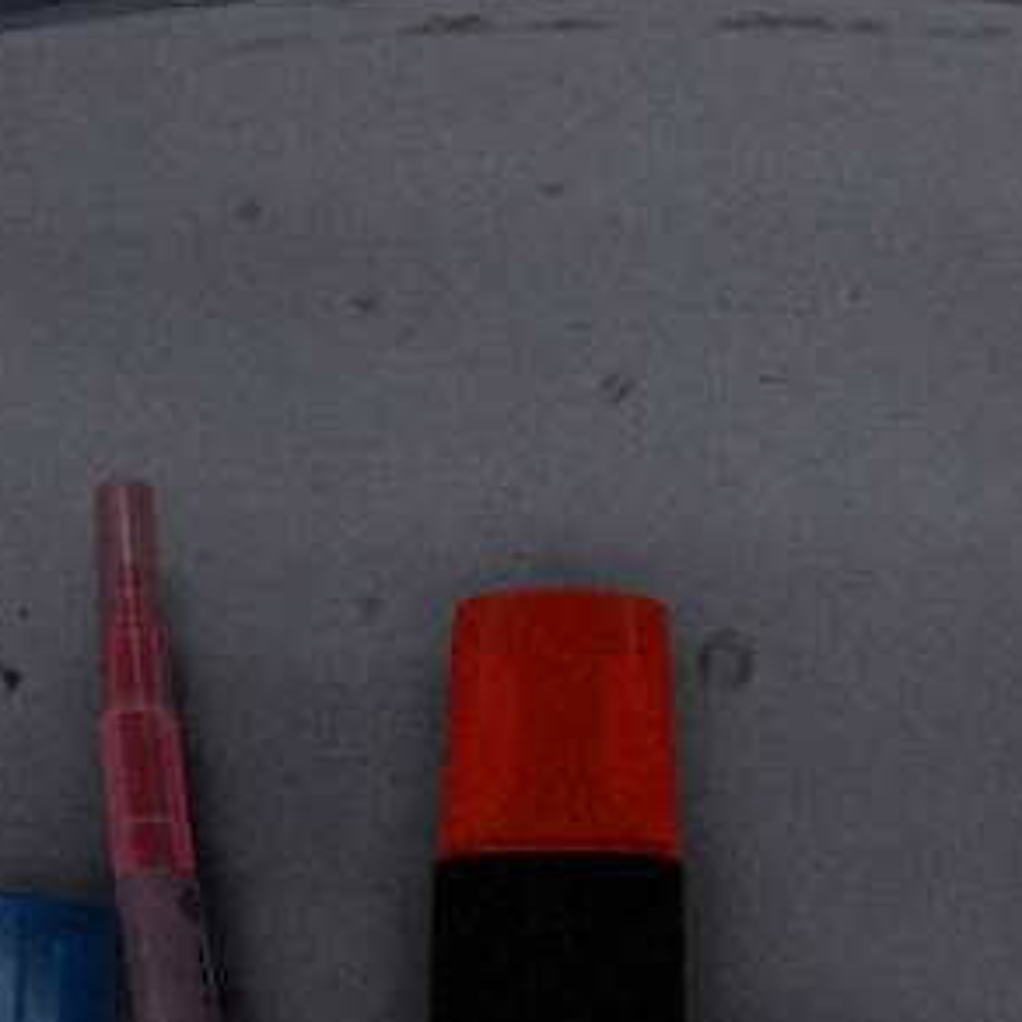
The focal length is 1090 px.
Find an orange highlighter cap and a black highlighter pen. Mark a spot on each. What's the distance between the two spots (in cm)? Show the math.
Orange highlighter cap: pixel (607, 747), depth ≈ 11.4 cm
Black highlighter pen: pixel (547, 988), depth ≈ 9.9 cm
Offset in the image plane ≈ 2.2 cm
Depth offset = 11.4 - 9.9 = 1.5 cm
Straight-line distance = √(offset in the image plane² + depth offset²) = √(2.2² + 1.5²) = 2.7 cm
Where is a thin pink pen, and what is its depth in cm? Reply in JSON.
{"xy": [169, 957], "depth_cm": 10.5}
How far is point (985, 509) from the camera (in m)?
0.151
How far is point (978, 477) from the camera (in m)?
0.154
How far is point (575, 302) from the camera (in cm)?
17.4
